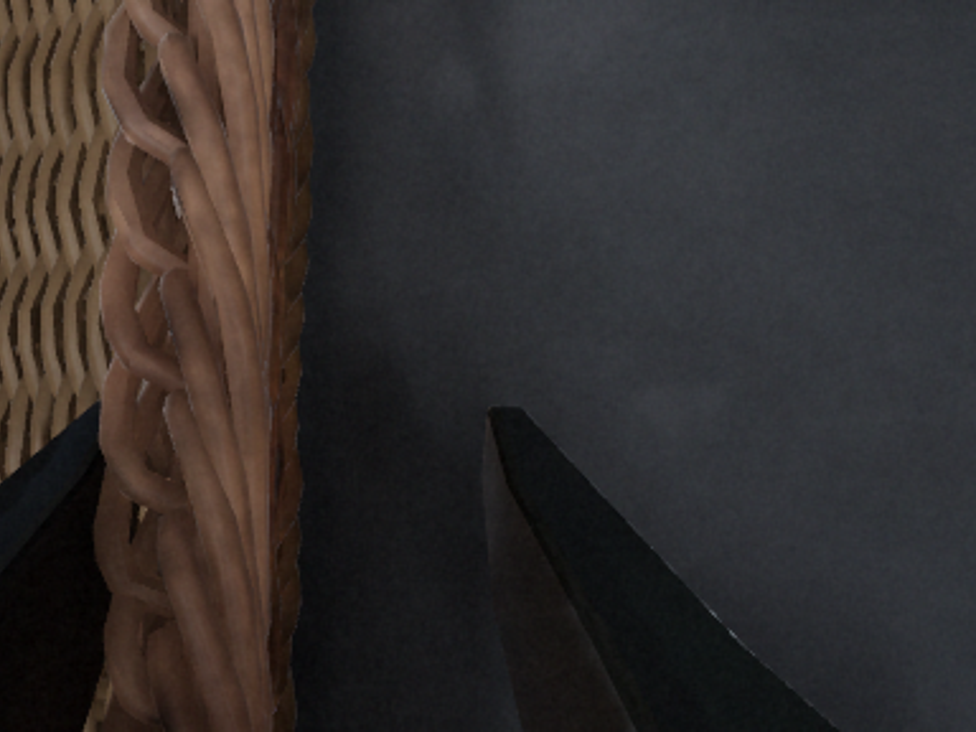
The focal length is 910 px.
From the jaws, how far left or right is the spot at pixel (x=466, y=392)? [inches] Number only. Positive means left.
-0.8

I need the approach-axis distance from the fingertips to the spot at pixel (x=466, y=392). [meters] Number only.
0.029

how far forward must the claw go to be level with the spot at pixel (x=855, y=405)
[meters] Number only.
0.010

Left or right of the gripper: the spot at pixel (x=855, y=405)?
right

